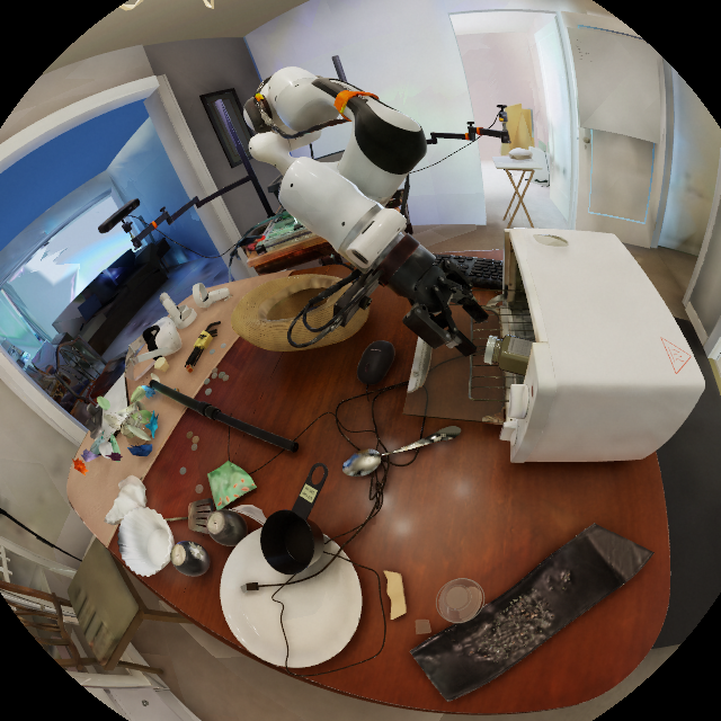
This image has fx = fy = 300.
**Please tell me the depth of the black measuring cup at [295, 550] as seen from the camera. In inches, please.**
13.8 inches.

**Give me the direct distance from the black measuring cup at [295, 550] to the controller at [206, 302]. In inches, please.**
36.8 inches.

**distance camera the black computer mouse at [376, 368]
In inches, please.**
21.4 inches.

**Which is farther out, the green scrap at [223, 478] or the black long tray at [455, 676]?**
The green scrap.

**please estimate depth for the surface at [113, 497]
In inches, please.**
20.3 inches.

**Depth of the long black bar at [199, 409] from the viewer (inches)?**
23.2 inches.

